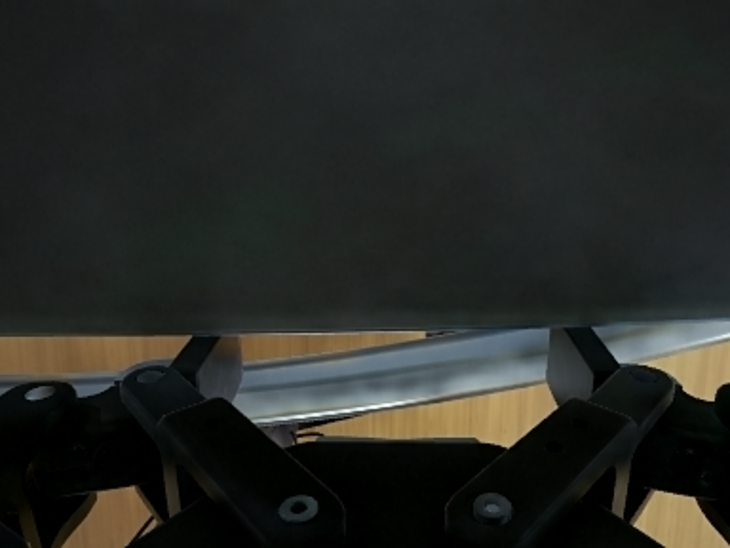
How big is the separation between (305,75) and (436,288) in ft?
0.181

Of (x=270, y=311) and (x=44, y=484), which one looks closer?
(x=44, y=484)

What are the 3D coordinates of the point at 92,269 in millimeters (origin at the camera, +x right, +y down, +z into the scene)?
(-63, -1, 143)

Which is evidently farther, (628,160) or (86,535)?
(86,535)

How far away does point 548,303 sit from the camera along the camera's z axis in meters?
0.140

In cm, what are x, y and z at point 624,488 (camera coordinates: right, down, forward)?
(4.6, 3.8, 10.6)

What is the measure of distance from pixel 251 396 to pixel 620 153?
140 millimetres

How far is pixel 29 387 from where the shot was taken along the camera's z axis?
0.122m

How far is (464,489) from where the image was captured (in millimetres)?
84

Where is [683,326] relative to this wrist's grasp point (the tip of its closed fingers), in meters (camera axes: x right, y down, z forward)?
(0.094, 0.002, 0.010)

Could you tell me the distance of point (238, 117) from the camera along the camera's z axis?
0.134 meters

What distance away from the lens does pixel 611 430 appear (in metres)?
0.096

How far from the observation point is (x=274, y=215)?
0.138m

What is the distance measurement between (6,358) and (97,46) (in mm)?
1098

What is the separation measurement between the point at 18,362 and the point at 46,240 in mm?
1067

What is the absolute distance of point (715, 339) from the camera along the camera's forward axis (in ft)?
0.633

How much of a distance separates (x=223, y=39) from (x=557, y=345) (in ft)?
0.358

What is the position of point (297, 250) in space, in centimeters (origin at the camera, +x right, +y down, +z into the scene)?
(-1.5, -0.5, 14.0)

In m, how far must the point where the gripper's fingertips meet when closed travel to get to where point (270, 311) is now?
0.050

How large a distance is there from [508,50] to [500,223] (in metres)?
0.037

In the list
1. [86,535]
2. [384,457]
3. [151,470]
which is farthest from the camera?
[86,535]

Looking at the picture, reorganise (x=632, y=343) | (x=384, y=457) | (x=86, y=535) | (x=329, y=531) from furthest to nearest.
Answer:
(x=86, y=535)
(x=632, y=343)
(x=384, y=457)
(x=329, y=531)

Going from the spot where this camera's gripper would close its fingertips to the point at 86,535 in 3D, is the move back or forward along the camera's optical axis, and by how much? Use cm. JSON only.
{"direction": "forward", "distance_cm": 94.4}

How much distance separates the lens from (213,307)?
0.471ft

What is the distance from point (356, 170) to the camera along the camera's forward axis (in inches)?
5.32

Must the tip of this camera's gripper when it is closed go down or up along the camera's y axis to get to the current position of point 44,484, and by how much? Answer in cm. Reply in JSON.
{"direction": "down", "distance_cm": 2.6}
